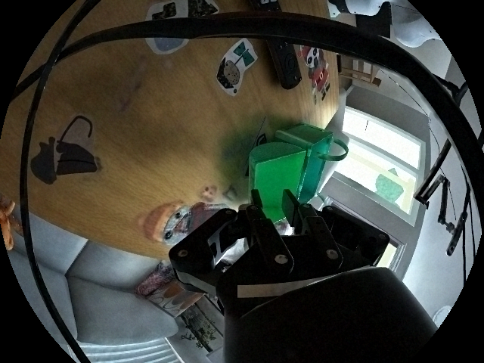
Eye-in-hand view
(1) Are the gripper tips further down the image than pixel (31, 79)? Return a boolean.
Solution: true
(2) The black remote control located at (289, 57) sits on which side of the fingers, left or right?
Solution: right
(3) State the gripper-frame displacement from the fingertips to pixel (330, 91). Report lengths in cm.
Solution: right 17.3 cm, up 16.2 cm and forward 19.5 cm
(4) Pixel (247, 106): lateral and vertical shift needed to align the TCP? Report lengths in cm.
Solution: left 2.1 cm and up 9.3 cm
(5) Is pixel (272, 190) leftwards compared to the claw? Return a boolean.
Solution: false
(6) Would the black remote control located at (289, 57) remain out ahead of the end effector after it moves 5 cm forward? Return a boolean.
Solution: false
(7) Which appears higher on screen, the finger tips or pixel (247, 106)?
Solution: pixel (247, 106)
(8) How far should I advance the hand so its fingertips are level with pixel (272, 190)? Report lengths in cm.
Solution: approximately 9.4 cm
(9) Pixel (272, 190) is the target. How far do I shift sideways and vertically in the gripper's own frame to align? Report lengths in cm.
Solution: right 2.3 cm and down 2.9 cm
